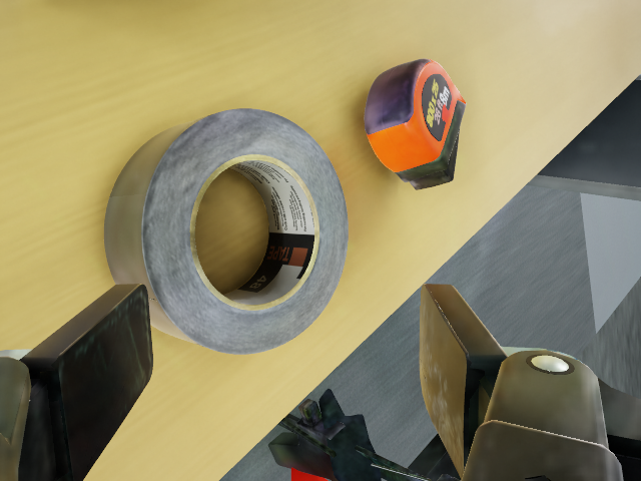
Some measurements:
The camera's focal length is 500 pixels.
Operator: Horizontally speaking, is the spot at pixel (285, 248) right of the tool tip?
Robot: no
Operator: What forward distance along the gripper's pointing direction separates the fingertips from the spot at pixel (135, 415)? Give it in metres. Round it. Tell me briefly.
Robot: 0.13 m along the approach axis.
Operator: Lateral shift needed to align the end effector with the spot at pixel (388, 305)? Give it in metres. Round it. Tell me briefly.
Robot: Approximately 0.06 m right.
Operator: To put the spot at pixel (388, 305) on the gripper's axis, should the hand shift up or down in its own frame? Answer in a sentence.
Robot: Shift down.
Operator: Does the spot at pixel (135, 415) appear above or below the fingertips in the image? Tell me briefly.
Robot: The spot at pixel (135, 415) appears below the fingertips in the image.
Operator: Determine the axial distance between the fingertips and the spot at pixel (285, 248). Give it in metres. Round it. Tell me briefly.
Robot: Approx. 0.19 m.
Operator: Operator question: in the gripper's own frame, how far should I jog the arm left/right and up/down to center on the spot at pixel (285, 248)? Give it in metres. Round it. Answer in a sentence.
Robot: The gripper should go 0.01 m left and 0.03 m down.
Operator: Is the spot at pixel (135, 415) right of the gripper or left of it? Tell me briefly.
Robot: Left, I think.
